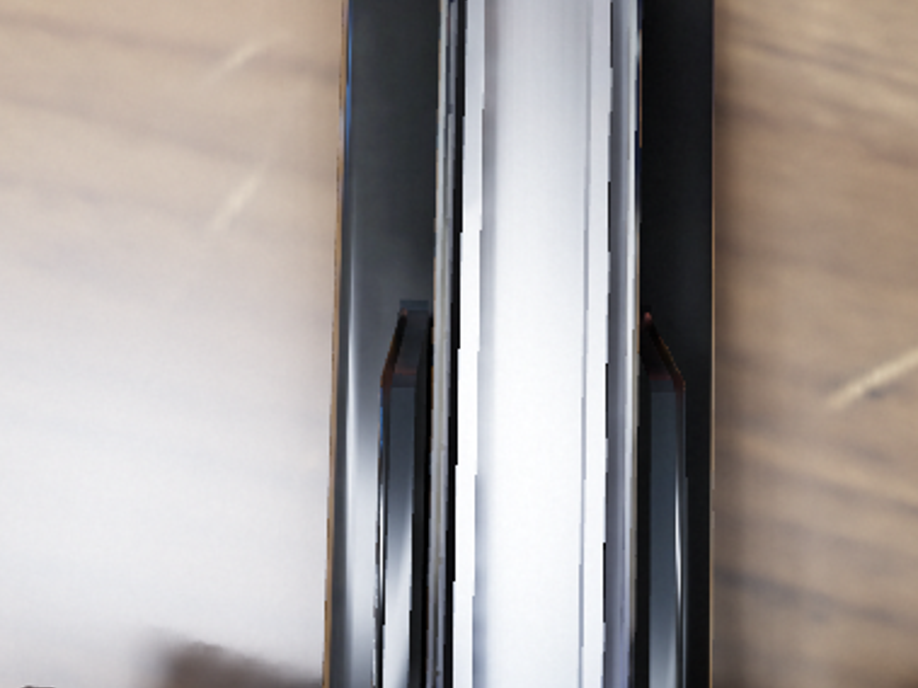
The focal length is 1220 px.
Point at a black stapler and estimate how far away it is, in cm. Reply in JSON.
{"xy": [488, 224], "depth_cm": 9.8}
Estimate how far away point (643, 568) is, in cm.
9.5
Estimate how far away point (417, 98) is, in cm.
11.5
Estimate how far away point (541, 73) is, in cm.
9.9
